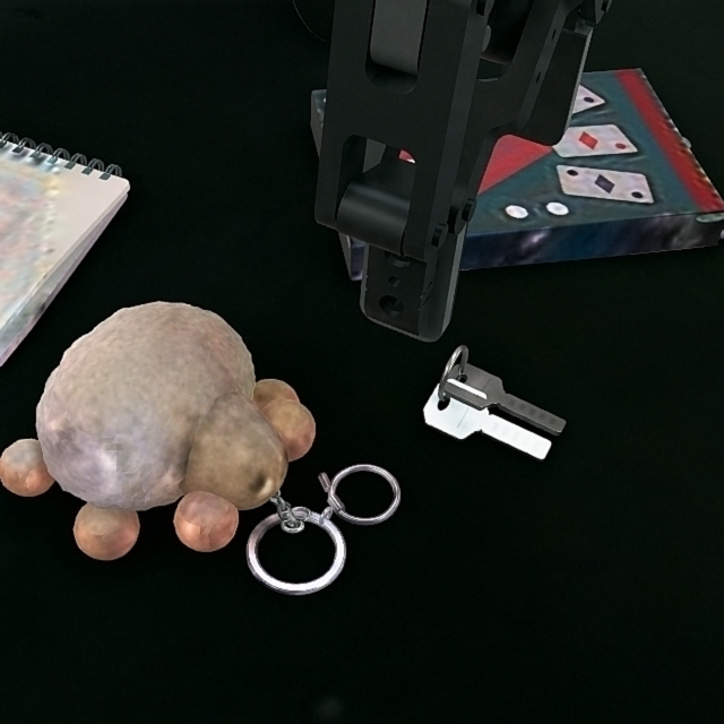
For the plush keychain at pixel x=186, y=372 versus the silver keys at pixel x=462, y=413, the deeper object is the silver keys.
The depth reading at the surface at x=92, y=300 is 37.2 cm.
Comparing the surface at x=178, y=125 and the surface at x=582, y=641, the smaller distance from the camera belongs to the surface at x=582, y=641.
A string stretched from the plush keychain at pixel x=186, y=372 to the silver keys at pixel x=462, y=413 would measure 9.6 cm.
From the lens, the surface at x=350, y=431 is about 33.8 cm away.
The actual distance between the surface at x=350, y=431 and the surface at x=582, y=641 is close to 9.8 cm.
